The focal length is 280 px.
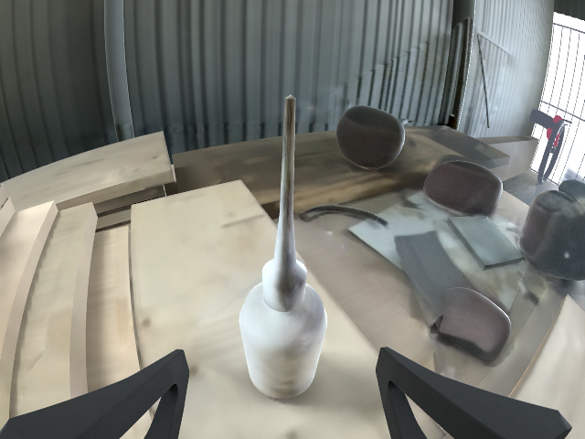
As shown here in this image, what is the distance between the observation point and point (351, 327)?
182 millimetres

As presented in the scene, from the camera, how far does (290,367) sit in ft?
0.363

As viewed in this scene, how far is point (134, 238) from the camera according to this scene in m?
0.252

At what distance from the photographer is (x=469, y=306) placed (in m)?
0.288

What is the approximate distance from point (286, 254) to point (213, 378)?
110mm

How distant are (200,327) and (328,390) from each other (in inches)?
3.76

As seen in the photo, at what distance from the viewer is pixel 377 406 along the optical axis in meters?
0.133

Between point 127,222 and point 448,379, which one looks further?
point 127,222

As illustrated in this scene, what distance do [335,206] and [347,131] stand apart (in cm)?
22.9

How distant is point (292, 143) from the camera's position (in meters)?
0.074

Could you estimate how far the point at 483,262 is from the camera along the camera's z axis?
39.2 cm

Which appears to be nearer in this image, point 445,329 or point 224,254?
point 224,254

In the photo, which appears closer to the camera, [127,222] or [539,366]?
[539,366]

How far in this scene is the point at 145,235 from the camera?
0.257 m

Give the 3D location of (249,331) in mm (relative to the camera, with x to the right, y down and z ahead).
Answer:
(-18, 46, 108)

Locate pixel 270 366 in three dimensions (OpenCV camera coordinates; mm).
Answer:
(-10, 65, 111)

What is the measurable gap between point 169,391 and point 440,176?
23.20 inches
